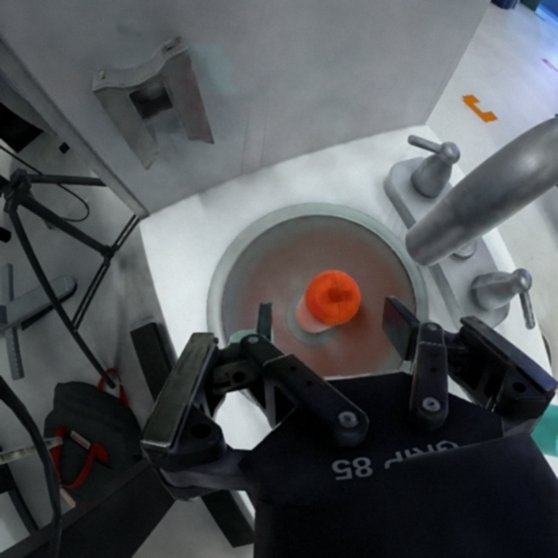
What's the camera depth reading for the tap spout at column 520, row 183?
About 5.9 cm.
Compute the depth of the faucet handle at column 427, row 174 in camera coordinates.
About 18.4 cm.
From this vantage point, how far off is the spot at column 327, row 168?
About 22.8 cm.
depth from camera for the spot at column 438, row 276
About 19.6 cm.
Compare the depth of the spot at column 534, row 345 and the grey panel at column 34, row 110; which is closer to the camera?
The grey panel at column 34, row 110.
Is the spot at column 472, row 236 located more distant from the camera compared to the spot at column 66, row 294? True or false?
False.
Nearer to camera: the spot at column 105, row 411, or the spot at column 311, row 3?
The spot at column 311, row 3.
